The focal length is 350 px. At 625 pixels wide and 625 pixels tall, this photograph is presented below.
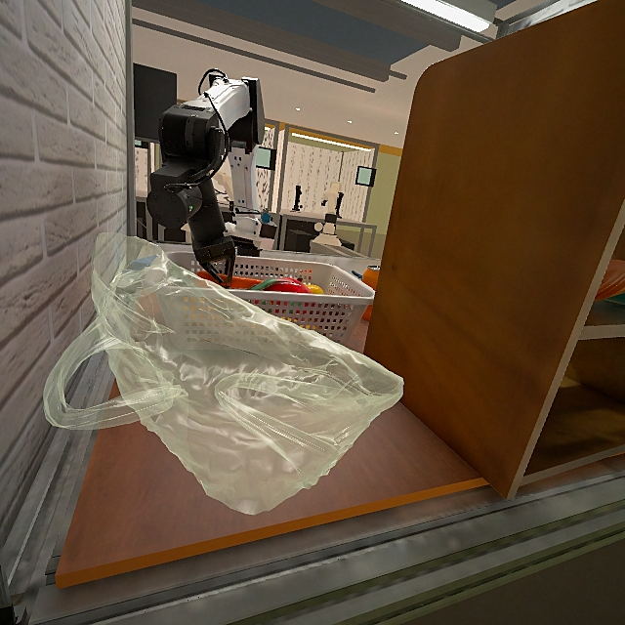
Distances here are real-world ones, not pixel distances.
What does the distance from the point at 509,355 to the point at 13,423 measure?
0.44 metres

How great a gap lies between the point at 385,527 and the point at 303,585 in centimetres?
8.6

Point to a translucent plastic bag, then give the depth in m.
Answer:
(191, 378), 0.432 m

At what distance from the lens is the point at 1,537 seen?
0.28 m

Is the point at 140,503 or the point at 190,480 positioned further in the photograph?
the point at 190,480

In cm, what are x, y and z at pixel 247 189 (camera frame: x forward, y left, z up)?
(80.1, 15.0, 28.3)

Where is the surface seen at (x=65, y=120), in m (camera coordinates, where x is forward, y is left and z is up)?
(0.400, 0.284, 0.221)

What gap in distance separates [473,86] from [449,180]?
0.09 metres

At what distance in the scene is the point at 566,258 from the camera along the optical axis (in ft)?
0.89

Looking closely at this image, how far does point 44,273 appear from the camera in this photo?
1.147 ft

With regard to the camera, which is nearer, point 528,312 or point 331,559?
point 331,559

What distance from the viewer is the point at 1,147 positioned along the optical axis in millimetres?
260

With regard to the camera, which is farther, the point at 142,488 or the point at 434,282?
the point at 434,282

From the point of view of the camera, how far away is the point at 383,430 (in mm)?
397

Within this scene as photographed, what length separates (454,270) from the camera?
37.2 centimetres

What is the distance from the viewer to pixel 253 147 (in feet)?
2.40

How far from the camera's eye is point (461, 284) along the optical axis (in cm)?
36.4

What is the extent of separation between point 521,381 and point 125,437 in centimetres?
36.7
